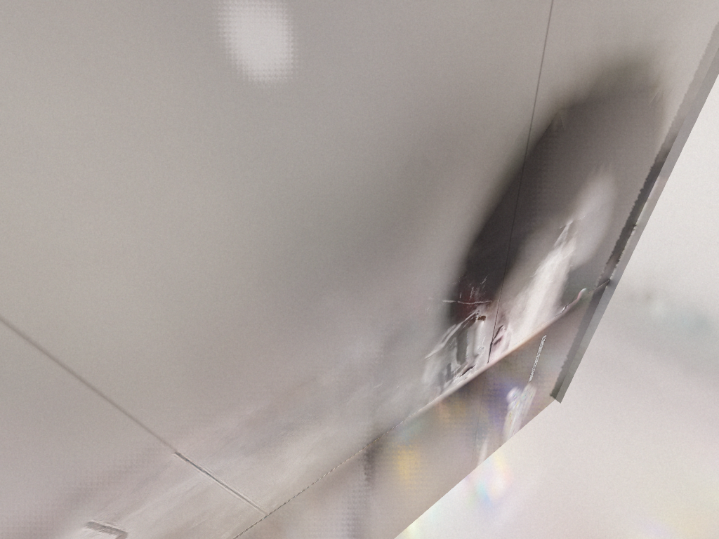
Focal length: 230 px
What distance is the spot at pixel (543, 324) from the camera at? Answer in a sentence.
Relative to the camera, the spot at pixel (543, 324) sits at a depth of 86.4 cm.
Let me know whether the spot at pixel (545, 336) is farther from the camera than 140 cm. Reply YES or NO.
NO
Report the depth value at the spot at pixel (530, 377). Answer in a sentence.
In this image, the depth of the spot at pixel (530, 377) is roughly 105.5 cm.
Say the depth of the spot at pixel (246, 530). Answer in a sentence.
The spot at pixel (246, 530) is at a depth of 53.6 cm.
